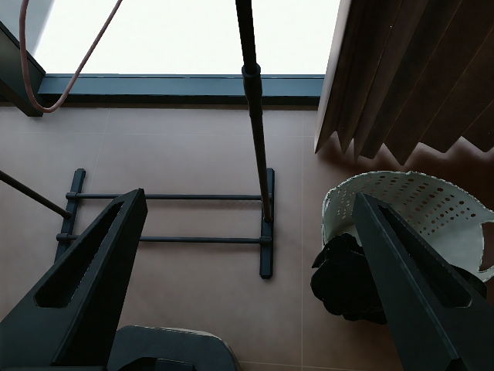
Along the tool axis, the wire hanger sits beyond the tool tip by 16.3 centimetres.
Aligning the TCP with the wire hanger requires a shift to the left.
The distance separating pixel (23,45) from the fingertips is 22.4 centimetres.
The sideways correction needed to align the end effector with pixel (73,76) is 14.9 centimetres left.
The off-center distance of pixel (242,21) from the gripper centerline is 0.2 centimetres left.
